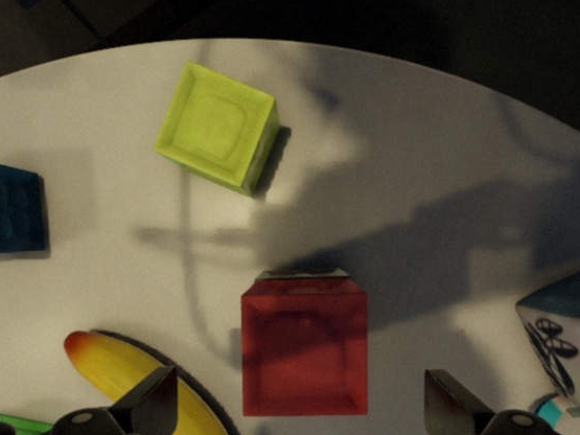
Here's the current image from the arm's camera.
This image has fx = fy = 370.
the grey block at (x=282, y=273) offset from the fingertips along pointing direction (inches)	5
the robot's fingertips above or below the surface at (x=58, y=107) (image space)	below
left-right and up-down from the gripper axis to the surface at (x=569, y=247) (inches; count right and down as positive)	(7, -2)
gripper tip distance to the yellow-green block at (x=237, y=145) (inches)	5
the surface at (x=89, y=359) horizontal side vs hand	left
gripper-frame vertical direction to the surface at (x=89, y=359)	down
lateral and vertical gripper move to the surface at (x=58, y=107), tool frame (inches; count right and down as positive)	(-7, -6)
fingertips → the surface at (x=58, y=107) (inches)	10
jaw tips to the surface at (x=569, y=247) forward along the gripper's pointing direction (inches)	5
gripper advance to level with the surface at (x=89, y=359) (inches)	4
